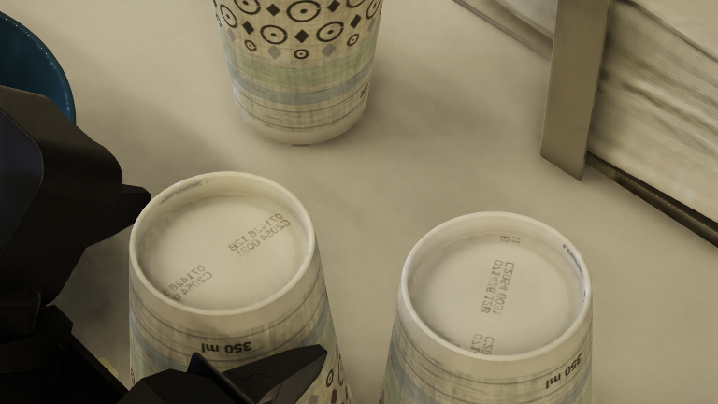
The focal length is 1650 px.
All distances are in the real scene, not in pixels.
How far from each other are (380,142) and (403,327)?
0.205 meters

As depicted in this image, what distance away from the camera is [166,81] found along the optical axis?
739mm

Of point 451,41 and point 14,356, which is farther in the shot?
point 451,41

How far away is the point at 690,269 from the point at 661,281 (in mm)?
14

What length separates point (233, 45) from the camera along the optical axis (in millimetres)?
676

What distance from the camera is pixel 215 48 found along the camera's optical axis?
753mm

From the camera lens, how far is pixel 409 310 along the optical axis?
0.510m

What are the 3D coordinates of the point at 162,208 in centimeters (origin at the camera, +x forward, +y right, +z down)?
(54.5, -6.5, 0.2)

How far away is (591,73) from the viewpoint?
0.652 m

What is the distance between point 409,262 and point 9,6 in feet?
1.074

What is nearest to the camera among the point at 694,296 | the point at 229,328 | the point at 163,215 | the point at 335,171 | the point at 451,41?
the point at 229,328

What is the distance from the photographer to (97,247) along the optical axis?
2.218 feet

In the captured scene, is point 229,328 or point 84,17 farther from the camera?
point 84,17

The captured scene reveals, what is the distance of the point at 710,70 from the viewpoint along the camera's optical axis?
0.628 meters

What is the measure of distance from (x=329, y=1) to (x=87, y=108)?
0.144 meters

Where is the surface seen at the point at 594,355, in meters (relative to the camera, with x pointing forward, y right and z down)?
(0.639, 0.091, 0.060)

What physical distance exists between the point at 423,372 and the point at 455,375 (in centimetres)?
1.3

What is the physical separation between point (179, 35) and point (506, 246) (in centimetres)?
27.3

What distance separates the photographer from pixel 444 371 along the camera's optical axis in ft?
1.671

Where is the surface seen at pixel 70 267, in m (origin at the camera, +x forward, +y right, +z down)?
(0.439, -0.077, 0.018)

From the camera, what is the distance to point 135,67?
74.5 cm

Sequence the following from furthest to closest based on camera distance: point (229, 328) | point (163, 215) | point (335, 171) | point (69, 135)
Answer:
1. point (335, 171)
2. point (163, 215)
3. point (229, 328)
4. point (69, 135)
